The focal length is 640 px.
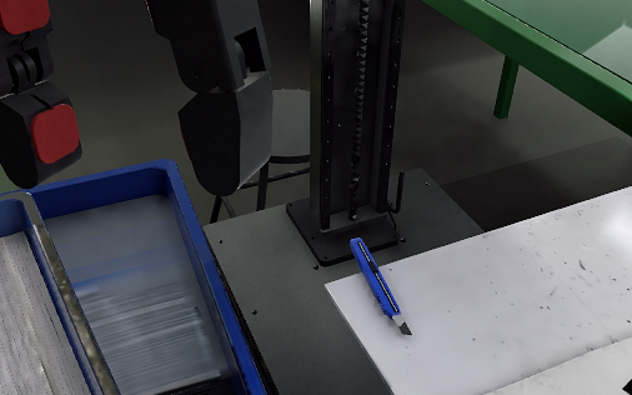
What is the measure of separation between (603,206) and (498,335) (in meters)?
0.27

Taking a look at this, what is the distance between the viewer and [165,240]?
1016 millimetres

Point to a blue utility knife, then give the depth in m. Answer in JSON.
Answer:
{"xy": [364, 255], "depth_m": 0.694}

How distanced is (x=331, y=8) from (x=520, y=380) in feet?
1.92

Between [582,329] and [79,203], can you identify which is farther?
[79,203]

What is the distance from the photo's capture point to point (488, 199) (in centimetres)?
201.8

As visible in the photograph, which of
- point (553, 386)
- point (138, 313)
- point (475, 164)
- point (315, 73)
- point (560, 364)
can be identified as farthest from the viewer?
point (475, 164)

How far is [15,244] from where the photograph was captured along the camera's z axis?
2.899 ft

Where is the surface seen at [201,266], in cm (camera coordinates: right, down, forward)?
(-16.0, 9.7, 89.1)

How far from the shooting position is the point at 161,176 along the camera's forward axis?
1083 mm

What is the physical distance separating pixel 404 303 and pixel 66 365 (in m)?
0.39

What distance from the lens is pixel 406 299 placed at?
0.66 meters

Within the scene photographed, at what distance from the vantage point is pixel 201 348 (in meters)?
0.85

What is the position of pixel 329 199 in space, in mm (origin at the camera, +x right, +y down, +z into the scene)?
(24, 3, 1149)

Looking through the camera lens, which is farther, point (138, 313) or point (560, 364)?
point (138, 313)

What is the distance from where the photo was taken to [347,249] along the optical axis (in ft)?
3.97

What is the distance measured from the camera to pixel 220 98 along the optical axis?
0.968 ft

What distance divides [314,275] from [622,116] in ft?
1.93
